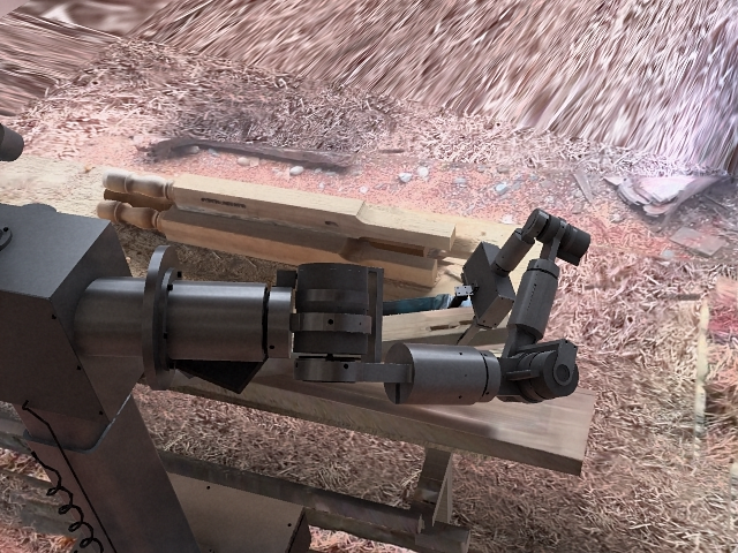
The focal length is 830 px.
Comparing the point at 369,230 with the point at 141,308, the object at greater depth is the point at 369,230.
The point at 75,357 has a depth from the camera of 121 centimetres.
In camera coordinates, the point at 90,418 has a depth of 132 centimetres.
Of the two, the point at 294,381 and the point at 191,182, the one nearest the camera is the point at 294,381.
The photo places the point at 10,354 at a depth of 126 centimetres.
